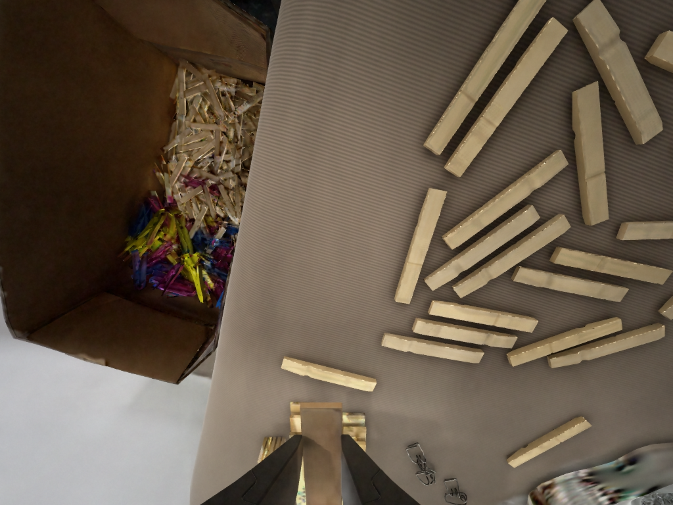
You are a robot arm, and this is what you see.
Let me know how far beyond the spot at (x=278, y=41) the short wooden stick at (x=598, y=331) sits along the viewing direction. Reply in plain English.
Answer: The gap is 3.4 cm.
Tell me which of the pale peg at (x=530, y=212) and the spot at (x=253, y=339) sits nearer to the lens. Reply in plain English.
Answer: The nearer one is the pale peg at (x=530, y=212).
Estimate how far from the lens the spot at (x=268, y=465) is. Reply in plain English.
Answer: Roughly 8.1 cm.
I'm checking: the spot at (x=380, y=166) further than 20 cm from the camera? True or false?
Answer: False
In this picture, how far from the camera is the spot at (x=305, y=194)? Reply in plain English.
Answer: The spot at (x=305, y=194) sits about 13.7 cm away.
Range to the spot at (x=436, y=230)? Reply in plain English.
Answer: About 14.3 cm.
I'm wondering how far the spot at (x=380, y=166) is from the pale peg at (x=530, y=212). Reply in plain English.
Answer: Estimated: 9.1 cm.
